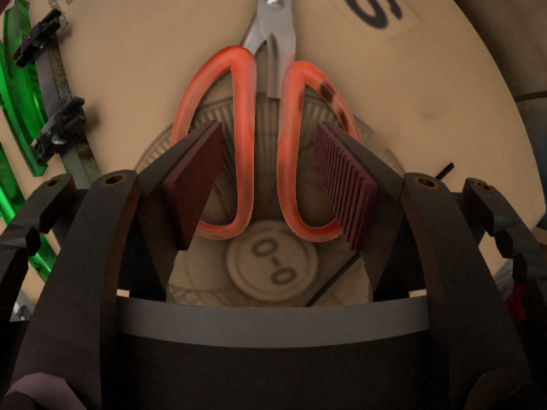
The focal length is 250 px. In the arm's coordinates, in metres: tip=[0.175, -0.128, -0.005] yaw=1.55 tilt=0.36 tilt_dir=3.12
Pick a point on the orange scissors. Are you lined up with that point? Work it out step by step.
Orange scissors: at (276, 32)
Spot straight below the gripper: (268, 143)
Gap right in the image ≈ 0.004 m
Gap up in the image ≈ 0.063 m
Image right, in the arm's axes = (cos(yaw), sin(yaw)) = (cos(1.55), sin(1.55)) = (0.021, 1.000)
Image up, in the arm's axes = (-sin(yaw), cos(yaw)) = (-1.000, 0.021)
Move = gap right × image right + gap up × image up = 0.004 × (0.021, 1.000) + 0.063 × (-1.000, 0.021) = (-0.063, 0.005) m
Goal = tip + move = (0.175, -0.128) + (-0.063, 0.005) = (0.112, -0.123) m
Distance to move = √((-0.063)² + 0.005²) = 0.063 m
Lined up (within 0.02 m)? 0.063 ≥ 0.02, so no
